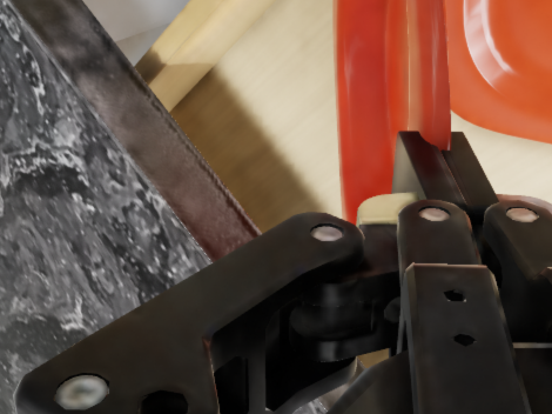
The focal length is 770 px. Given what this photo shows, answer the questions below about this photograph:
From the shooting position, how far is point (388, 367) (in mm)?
97

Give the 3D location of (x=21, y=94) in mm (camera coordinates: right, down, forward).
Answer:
(-118, -52, 362)

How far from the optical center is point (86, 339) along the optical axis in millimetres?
97

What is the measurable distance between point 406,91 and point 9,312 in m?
0.294

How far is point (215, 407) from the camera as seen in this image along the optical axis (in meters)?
0.087

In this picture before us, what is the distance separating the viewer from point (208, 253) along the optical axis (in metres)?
0.342

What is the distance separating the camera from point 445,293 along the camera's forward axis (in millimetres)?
99

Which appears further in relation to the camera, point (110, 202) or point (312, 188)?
point (312, 188)

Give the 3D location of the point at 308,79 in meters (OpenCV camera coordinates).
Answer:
(0.019, -0.076, 0.455)

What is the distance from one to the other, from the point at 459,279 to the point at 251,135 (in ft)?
1.313

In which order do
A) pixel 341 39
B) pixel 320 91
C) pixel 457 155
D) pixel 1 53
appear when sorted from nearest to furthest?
1. pixel 457 155
2. pixel 341 39
3. pixel 1 53
4. pixel 320 91

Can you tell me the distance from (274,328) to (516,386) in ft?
0.156

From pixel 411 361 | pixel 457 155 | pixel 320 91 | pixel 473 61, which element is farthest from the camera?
pixel 320 91

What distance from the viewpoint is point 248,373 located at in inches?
4.29

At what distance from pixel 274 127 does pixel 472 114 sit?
134mm

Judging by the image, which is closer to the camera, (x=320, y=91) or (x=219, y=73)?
(x=320, y=91)

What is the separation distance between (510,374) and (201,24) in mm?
325

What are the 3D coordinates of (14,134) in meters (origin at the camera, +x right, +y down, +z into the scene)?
(-0.126, -0.035, 0.377)

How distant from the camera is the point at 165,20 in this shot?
44.8 centimetres

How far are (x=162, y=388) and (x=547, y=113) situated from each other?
1.087ft

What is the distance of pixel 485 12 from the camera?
0.378m

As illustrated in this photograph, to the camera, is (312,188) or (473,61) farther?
(312,188)

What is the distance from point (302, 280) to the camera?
0.113 metres
